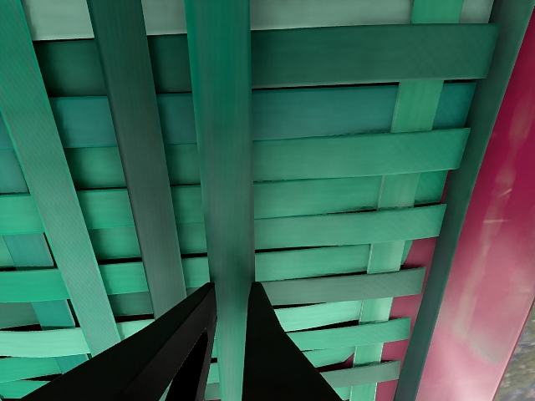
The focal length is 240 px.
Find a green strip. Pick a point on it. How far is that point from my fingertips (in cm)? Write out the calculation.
Where the fingertips would meet: at (234, 296), depth ≈ 8.7 cm
Green strip: at (50, 201), depth ≈ 8.6 cm
Forward = object depth - fingertip depth = 8.6 - 8.7 = -0.1 cm
Right of the fingertips ≈ -6.6 cm
Down from the fingertips ≈ -3.4 cm
Total distance = sqrt(forward^2 + right^2 + down^2) = sqrt((-0.1)^2 + (-6.6)^2 + (-3.4)^2) = 7.4 cm
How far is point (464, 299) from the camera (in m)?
0.124
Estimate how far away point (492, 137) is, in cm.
9.6
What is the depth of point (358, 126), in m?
0.085
